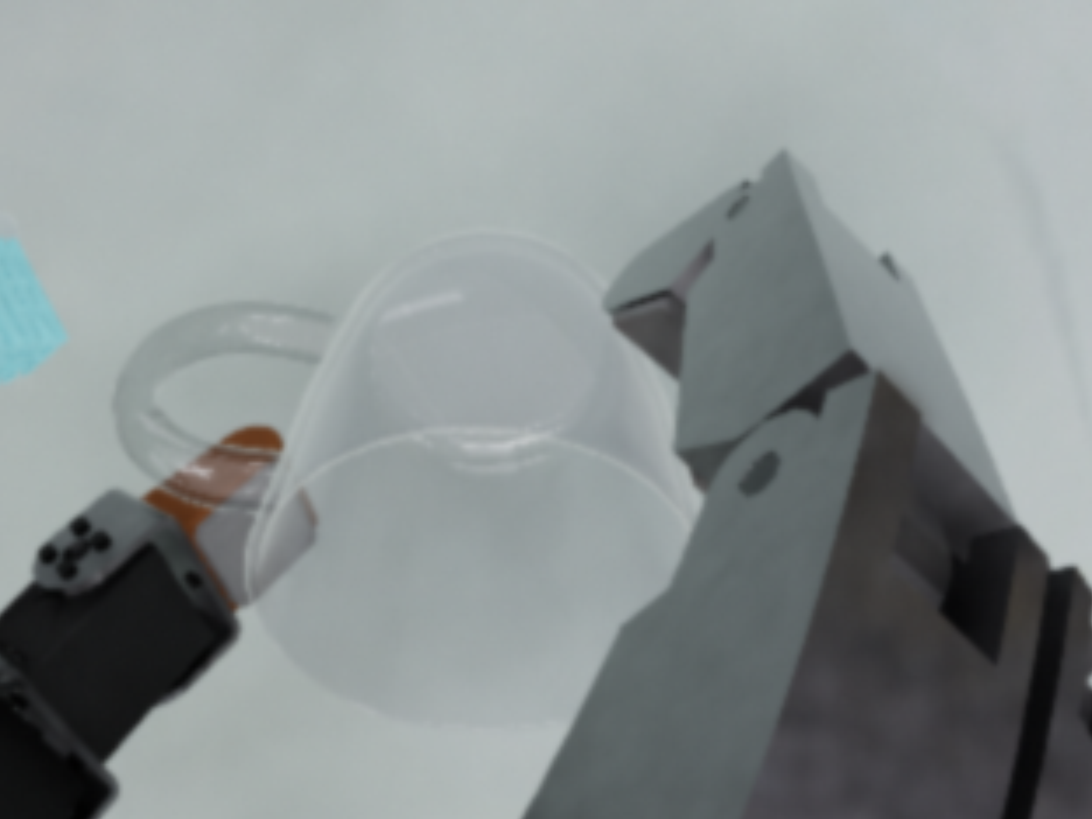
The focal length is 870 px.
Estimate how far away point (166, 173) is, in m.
0.222
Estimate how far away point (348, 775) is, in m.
0.364
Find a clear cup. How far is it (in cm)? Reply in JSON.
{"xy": [530, 547], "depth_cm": 19.8}
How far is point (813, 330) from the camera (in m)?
0.080
